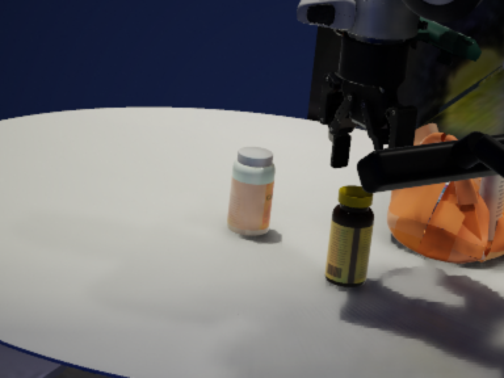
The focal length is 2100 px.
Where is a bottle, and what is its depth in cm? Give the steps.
Location: (343, 268)
Edge pixels: (344, 287), (354, 207)
Size in pixels = √((354 - 344)² + (287 - 207)²) = 81 px
Real size ≈ 9.3 cm
Depth = focal length · real size / size in pixels = 2100 · 9.3 / 81 = 241.1 cm
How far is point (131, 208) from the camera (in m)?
2.53
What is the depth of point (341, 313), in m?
2.30
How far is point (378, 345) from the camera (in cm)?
222.7
